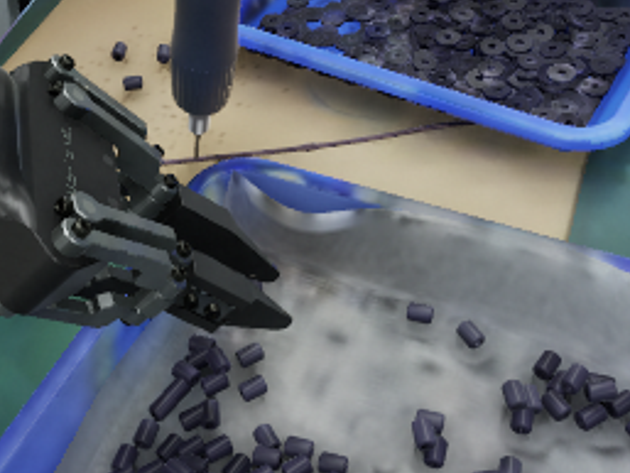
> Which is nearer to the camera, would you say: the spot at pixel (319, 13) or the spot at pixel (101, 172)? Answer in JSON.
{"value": "spot at pixel (101, 172)"}
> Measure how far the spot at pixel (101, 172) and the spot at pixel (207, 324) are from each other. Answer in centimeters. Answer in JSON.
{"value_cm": 6.6}
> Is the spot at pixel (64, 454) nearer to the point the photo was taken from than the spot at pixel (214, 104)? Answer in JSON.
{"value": true}
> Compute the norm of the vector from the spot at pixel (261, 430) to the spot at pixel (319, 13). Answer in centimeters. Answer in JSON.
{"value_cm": 29.0}
